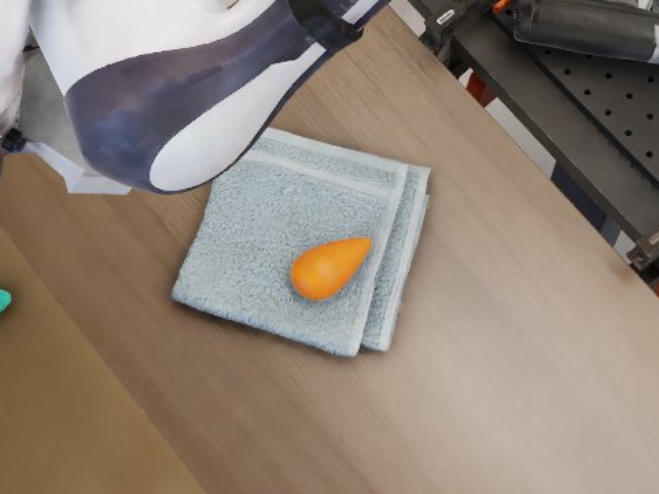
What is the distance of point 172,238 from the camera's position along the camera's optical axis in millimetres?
1269

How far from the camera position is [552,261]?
1261 mm

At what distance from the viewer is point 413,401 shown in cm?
121.6

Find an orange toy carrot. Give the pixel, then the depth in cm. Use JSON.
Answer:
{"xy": [327, 277], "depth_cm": 121.0}

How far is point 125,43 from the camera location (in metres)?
0.737

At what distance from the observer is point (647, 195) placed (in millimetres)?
1279

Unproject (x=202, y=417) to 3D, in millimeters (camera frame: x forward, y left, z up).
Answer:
(1210, 101, -136)

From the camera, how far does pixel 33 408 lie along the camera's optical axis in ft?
3.539

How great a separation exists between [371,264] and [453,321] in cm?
8.2

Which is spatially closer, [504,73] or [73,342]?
[73,342]

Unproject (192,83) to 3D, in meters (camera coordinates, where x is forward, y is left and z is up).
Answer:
(0.727, 0.065, 0.078)

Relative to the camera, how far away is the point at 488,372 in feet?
4.019

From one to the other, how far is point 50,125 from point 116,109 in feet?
0.482

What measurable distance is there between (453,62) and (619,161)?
0.184 meters

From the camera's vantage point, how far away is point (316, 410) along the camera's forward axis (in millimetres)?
1213

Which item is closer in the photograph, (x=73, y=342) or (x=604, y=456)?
(x=73, y=342)

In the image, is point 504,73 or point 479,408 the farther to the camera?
point 504,73

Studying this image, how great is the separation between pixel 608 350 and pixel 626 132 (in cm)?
19.2
